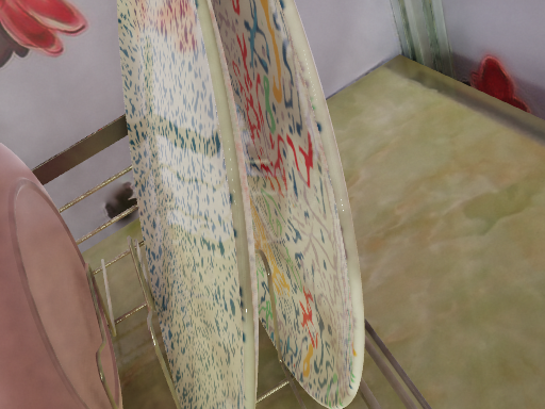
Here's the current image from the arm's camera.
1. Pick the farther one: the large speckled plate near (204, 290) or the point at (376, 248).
the point at (376, 248)
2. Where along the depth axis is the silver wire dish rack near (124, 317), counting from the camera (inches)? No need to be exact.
13 inches
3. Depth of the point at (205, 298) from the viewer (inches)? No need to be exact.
8 inches
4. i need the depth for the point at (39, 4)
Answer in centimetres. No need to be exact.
34 centimetres
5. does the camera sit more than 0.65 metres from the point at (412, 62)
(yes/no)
no
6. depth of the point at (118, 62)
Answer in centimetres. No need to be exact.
37 centimetres
